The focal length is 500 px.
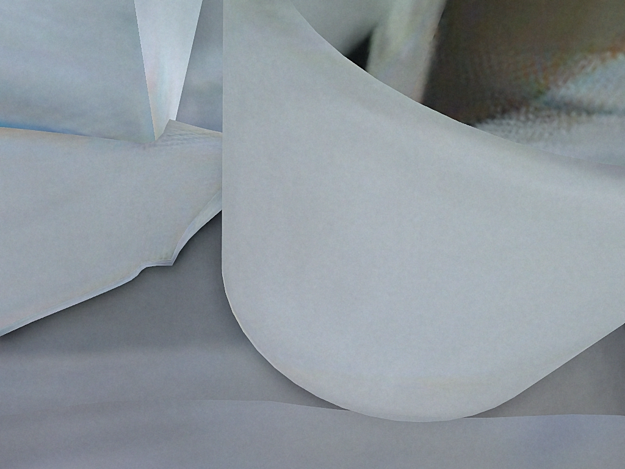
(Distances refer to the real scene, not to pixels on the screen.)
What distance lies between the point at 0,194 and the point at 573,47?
0.469ft

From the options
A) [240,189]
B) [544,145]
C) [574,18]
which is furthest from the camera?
[544,145]

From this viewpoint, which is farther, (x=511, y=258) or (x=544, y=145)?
(x=544, y=145)

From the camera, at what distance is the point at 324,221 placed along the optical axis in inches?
2.85

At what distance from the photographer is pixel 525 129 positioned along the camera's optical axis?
14.0 centimetres

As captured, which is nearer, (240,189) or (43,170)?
(240,189)

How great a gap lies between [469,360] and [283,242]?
3.9cm

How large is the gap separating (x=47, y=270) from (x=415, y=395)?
91 mm

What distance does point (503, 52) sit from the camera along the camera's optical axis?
5.08 inches

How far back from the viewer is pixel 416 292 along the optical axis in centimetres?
7.4

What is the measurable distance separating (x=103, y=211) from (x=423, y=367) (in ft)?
0.29

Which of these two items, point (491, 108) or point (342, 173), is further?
point (491, 108)

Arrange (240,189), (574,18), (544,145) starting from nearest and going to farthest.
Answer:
(240,189) → (574,18) → (544,145)

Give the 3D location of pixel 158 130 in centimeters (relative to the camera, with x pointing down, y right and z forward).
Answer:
(-2.8, -4.2, 13.7)

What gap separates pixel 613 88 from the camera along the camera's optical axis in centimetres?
11.8

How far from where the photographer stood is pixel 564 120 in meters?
0.13

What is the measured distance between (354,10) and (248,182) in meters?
0.06

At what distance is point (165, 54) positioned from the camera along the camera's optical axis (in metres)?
0.13

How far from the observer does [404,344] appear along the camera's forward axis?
0.286ft

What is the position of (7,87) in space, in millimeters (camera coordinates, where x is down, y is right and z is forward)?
(-35, -74, 121)

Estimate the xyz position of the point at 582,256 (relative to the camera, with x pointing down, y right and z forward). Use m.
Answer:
(0.003, 0.033, 0.062)

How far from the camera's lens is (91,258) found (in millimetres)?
126
